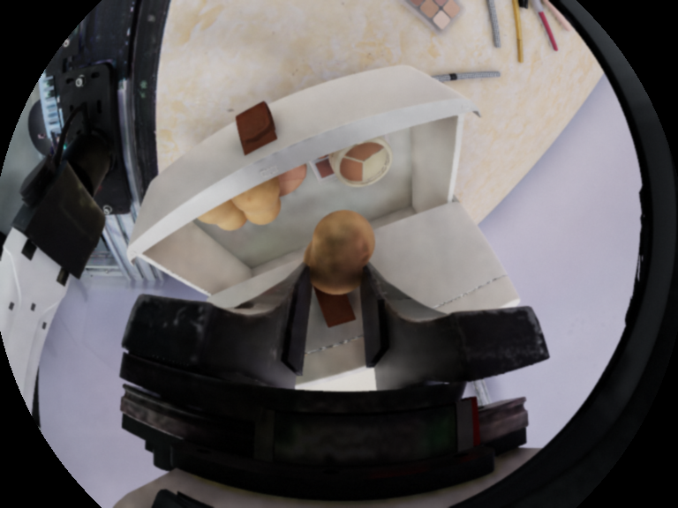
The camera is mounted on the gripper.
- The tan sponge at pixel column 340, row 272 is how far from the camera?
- 12.6 centimeters
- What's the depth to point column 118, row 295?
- 33.3 centimeters
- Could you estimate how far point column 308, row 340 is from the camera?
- 16.0 centimeters
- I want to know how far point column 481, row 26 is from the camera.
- 15.9 centimeters
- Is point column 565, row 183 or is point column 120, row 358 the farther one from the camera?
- point column 565, row 183
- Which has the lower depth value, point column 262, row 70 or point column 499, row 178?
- point column 262, row 70
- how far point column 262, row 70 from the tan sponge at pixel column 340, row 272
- 21.4 centimeters
